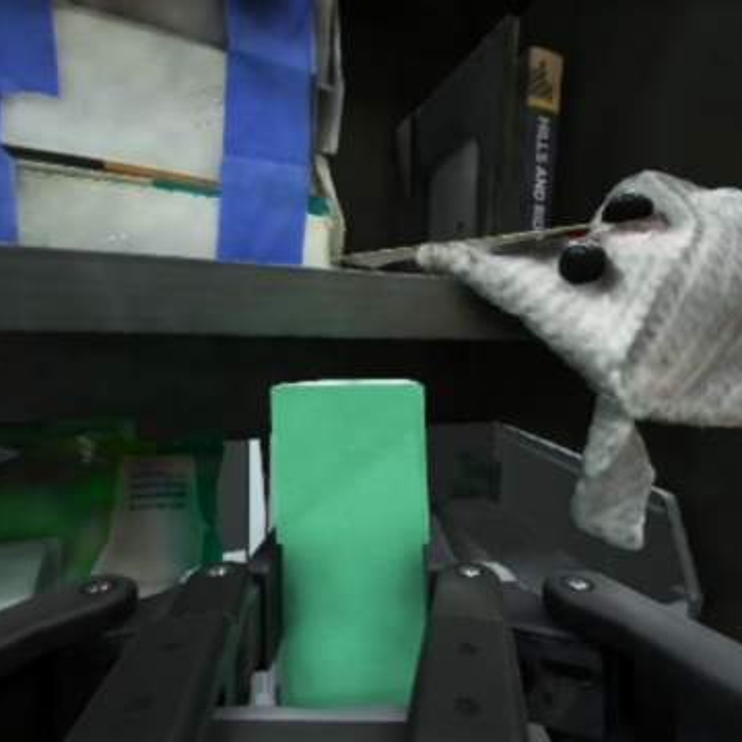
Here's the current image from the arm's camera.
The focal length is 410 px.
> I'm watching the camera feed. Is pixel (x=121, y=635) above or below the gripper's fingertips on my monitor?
below
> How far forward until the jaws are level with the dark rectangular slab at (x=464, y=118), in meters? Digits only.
0.256
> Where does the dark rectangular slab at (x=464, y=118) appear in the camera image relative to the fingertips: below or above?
above
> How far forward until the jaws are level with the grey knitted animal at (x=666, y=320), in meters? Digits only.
0.028
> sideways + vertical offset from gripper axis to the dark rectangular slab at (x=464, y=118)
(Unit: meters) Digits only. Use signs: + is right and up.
+0.081, +0.297
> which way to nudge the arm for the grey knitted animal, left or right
right
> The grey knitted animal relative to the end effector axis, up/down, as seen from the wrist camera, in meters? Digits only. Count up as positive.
+0.073
